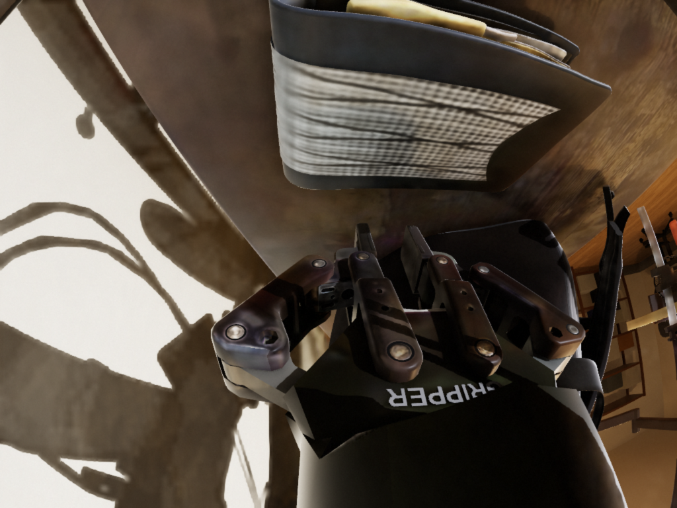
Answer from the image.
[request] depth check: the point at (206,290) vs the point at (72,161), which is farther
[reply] point at (206,290)
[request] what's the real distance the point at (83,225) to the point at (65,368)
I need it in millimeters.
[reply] 59
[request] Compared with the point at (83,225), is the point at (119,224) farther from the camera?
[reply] Yes
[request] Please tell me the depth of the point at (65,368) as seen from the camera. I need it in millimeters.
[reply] 75
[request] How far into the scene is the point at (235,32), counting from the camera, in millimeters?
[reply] 80
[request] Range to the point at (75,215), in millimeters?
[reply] 90
